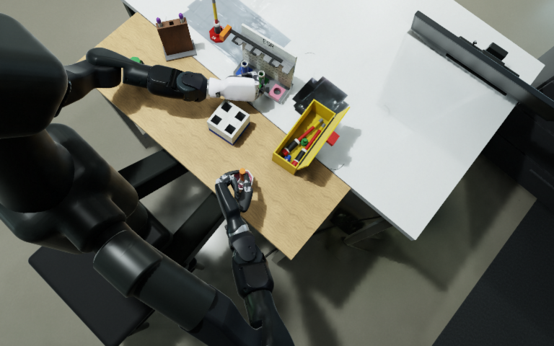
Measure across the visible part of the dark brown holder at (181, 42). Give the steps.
Real size ~ 8.9 cm
Opposite edges: (162, 43), (190, 35)
Size in the image = sqrt((190 - 162)**2 + (43 - 35)**2) = 29 px
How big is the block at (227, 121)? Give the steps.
Real size ~ 10.9 cm
Opposite edges: (218, 136), (238, 107)
Size in the image = sqrt((238 - 218)**2 + (136 - 107)**2) = 35 px
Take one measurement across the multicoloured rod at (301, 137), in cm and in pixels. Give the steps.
Real size ~ 17.4 cm
Opposite edges: (282, 154), (323, 119)
Size in the image = sqrt((323 - 282)**2 + (154 - 119)**2) = 54 px
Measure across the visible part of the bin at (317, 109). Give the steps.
Real size ~ 22.5 cm
Opposite edges: (286, 170), (331, 111)
Size in the image = sqrt((331 - 286)**2 + (170 - 111)**2) = 74 px
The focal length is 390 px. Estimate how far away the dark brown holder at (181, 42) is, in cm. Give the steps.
Distance from the camera = focal length * real size / size in the image = 390 * 8.9 / 29 = 119.7 cm
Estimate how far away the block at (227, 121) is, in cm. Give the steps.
Distance from the camera = focal length * real size / size in the image = 390 * 10.9 / 35 = 121.5 cm
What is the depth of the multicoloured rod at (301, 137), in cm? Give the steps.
Distance from the camera = focal length * real size / size in the image = 390 * 17.4 / 54 = 125.7 cm
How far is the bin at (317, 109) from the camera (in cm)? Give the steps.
Distance from the camera = focal length * real size / size in the image = 390 * 22.5 / 74 = 118.6 cm
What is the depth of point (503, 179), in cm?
200.2
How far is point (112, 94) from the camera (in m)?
1.198
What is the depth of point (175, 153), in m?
1.159
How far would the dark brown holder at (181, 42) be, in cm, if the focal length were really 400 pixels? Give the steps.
Distance from the camera = focal length * real size / size in the image = 400 * 8.9 / 29 = 122.8 cm
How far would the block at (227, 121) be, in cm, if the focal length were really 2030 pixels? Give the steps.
Distance from the camera = focal length * real size / size in the image = 2030 * 10.9 / 35 = 632.2 cm
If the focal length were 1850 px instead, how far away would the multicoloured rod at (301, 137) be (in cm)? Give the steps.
Distance from the camera = focal length * real size / size in the image = 1850 * 17.4 / 54 = 596.1 cm
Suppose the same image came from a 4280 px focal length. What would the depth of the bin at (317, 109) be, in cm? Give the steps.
Distance from the camera = focal length * real size / size in the image = 4280 * 22.5 / 74 = 1301.4 cm
